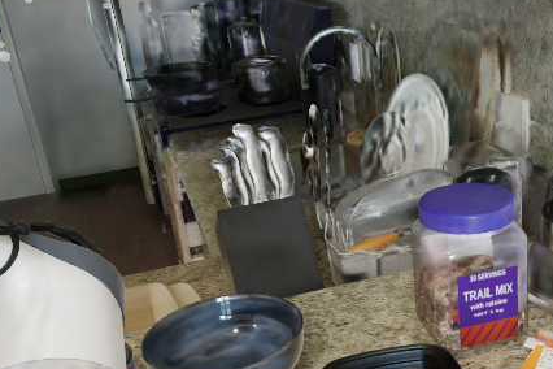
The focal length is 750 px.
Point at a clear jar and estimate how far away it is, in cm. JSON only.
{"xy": [479, 308], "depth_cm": 87.9}
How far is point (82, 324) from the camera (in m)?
0.47
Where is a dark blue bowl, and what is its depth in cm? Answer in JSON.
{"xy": [233, 352], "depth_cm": 93.1}
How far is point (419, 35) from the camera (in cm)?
183.5
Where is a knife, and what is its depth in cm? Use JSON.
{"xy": [253, 163], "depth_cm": 117.6}
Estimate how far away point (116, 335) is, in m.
0.50
